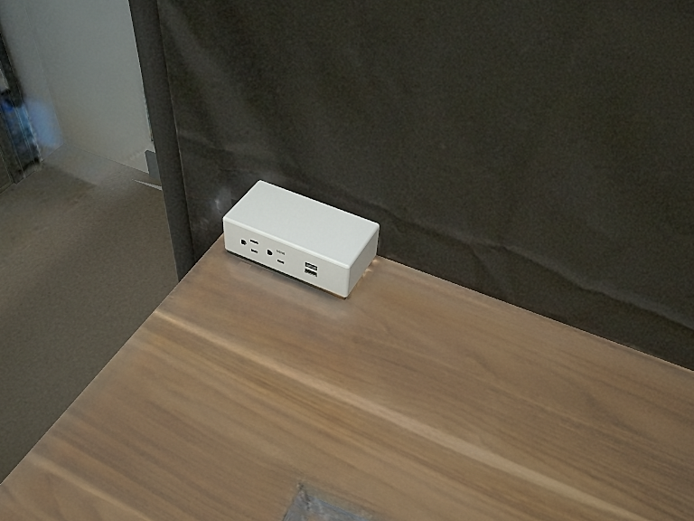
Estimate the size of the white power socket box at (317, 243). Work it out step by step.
True size ≈ 14.8 cm
Opposite edges: (231, 209), (368, 264)
Size in pixels = √((368 − 231)² + (264 − 209)²) = 148 px
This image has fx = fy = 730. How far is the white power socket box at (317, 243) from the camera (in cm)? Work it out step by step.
Depth = focal length × true size / size in pixels = 730 × 14.8 / 148 = 73.0 cm
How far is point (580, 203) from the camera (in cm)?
60.5
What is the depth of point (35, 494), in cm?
56.6
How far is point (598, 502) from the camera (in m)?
0.58
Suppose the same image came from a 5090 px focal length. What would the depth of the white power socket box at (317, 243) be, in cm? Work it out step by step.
Depth = focal length × true size / size in pixels = 5090 × 14.8 / 148 = 509.0 cm
